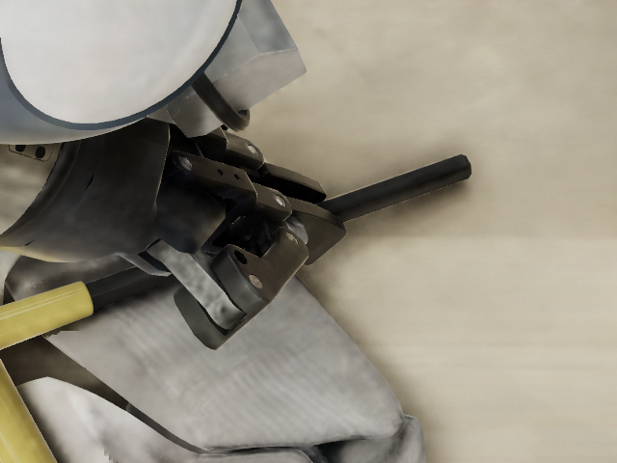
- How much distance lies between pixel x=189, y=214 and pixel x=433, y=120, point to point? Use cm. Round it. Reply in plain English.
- Around 16 centimeters.
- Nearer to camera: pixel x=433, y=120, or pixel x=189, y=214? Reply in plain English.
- Pixel x=189, y=214 is closer.
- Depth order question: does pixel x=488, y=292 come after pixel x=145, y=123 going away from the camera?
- yes
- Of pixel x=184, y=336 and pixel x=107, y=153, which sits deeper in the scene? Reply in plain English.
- Pixel x=184, y=336, by depth.
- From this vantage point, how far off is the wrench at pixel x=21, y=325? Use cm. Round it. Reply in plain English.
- Approximately 78 centimeters.
